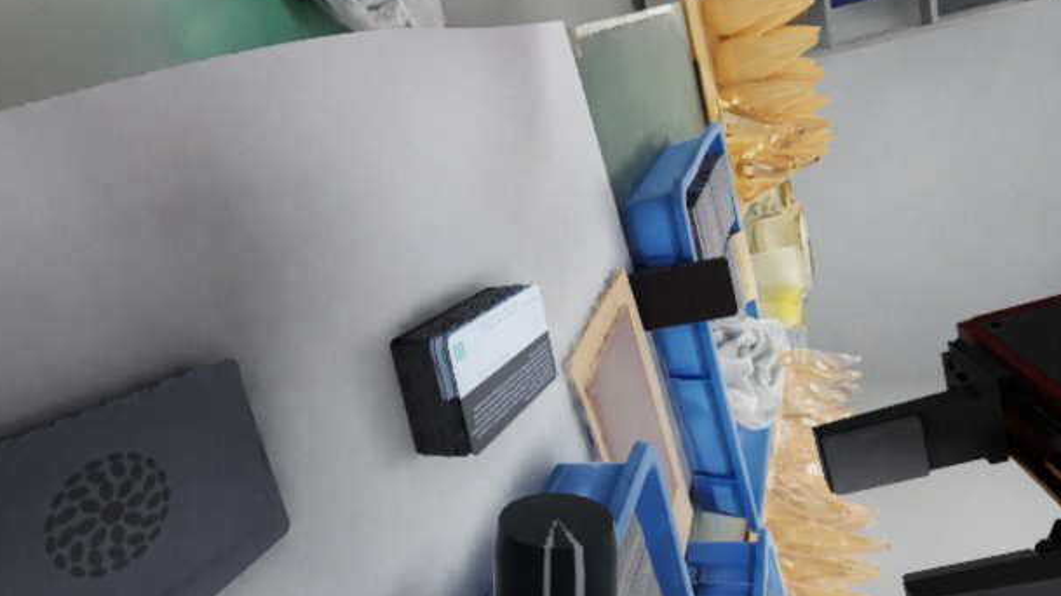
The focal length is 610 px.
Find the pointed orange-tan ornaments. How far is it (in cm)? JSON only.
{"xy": [758, 60], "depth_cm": 94.0}
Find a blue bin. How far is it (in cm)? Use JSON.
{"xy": [746, 453], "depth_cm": 70.1}
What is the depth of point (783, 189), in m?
1.288
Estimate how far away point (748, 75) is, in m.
0.958
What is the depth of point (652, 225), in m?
0.529
